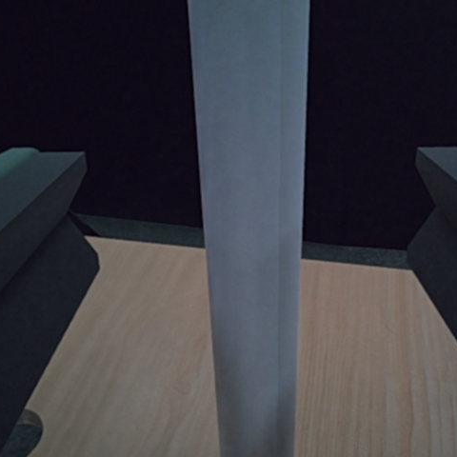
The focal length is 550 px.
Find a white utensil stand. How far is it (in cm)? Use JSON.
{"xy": [257, 161], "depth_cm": 8.9}
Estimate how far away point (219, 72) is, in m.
0.083
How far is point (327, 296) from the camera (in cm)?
51.3
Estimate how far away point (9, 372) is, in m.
0.063
